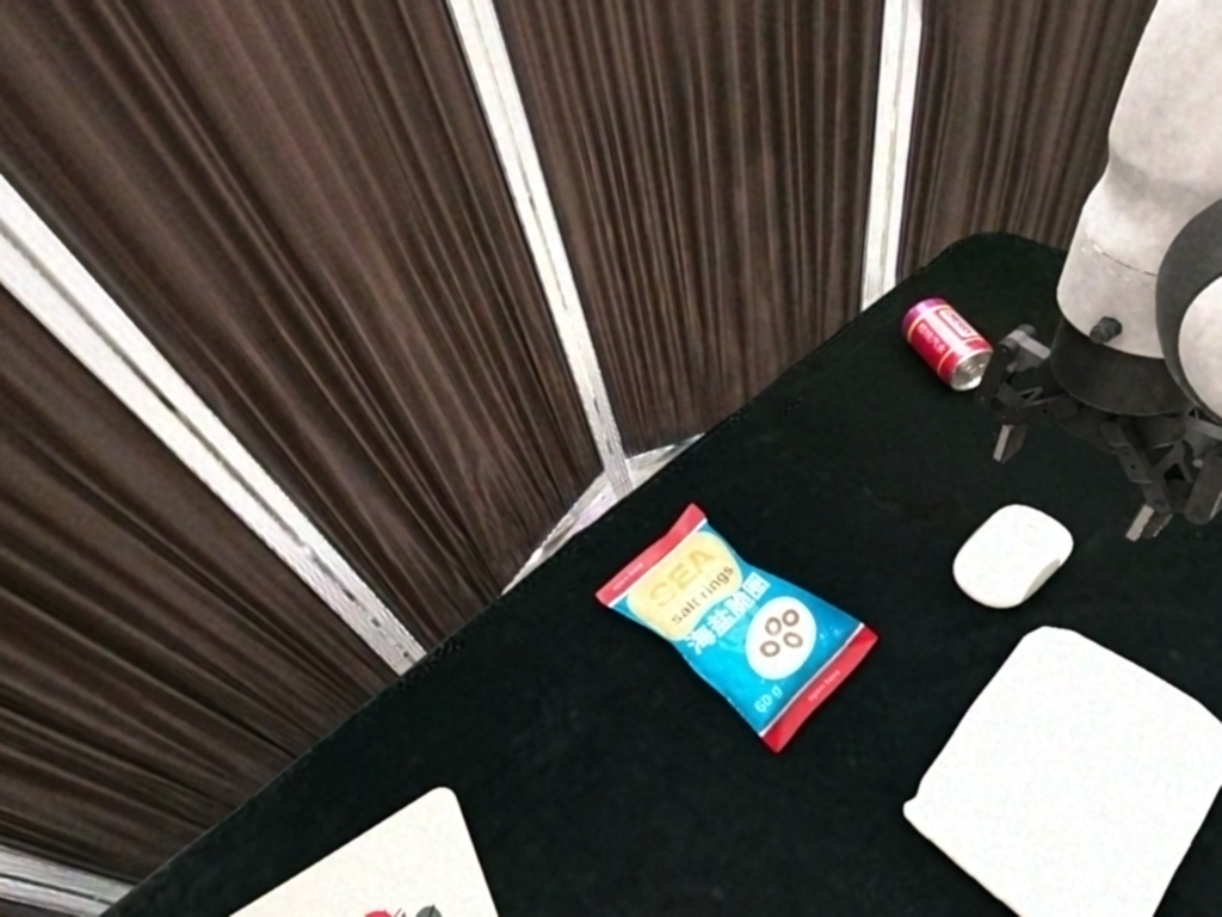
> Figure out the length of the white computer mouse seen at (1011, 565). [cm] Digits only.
9
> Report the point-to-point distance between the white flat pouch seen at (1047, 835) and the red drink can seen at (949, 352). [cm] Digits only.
41
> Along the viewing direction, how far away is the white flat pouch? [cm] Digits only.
45
